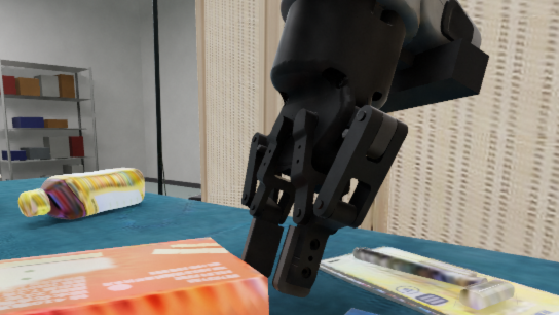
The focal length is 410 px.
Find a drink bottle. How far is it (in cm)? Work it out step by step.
Position in the image: (77, 196)
Edge pixels: (90, 171), (95, 213)
Apparent span = √((95 − 90)² + (213 − 171)²) = 42 px
Physical span ≈ 6.3 cm
Depth = focal length × physical span / apparent span = 410 × 6.3 / 42 = 61.5 cm
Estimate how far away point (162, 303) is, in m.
0.186
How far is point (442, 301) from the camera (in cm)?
28.2
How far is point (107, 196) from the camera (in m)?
0.613
